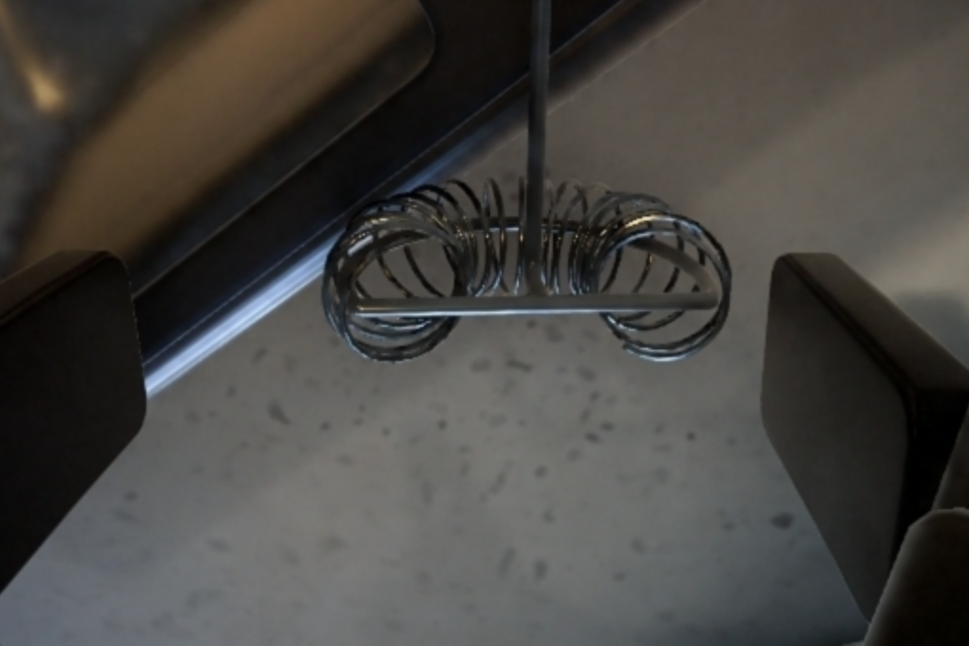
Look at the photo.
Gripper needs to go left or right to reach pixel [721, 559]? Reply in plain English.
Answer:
Looks like right.
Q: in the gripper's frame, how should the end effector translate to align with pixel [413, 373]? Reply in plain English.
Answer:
Correction is 0.5 inches to the left and 1.4 inches down.
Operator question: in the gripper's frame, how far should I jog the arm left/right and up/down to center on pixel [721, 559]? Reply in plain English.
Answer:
The in-plane displacement from the gripper axis to pixel [721, 559] amounts to 2.0 inches to the right and 3.0 inches down.
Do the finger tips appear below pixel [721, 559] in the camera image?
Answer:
No.
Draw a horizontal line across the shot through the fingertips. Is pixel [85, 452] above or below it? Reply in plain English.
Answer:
In the shot, pixel [85, 452] is below the fingertips.
